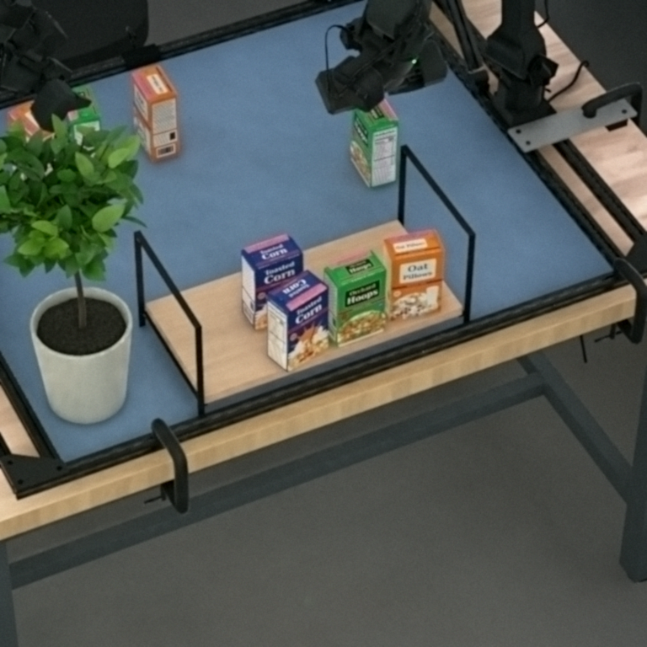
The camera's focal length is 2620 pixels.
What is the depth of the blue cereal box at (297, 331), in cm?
373.1
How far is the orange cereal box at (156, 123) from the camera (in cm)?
394.4
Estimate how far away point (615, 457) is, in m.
4.269
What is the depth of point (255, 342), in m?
3.580
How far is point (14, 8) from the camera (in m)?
3.345
